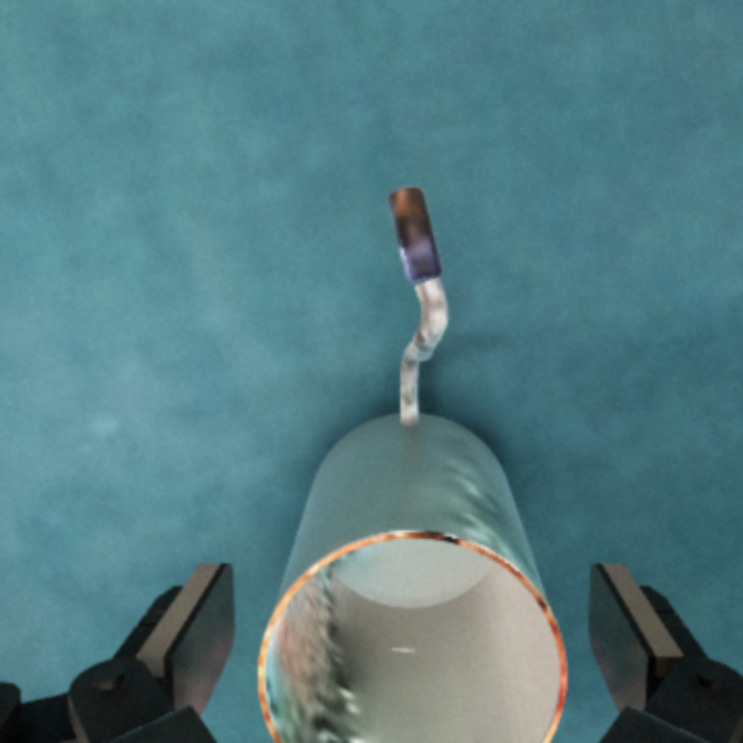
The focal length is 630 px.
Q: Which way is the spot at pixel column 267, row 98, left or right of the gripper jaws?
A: left
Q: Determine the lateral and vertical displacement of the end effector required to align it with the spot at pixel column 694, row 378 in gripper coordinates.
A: right 91 millimetres, up 41 millimetres
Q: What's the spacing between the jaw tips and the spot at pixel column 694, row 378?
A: 113 millimetres
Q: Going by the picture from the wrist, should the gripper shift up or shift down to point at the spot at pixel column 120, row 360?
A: up
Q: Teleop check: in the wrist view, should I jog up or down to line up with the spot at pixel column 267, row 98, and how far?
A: up 130 millimetres
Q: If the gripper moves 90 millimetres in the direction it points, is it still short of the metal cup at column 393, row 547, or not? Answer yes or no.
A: no
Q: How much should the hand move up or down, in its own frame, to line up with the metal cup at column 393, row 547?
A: down 15 millimetres
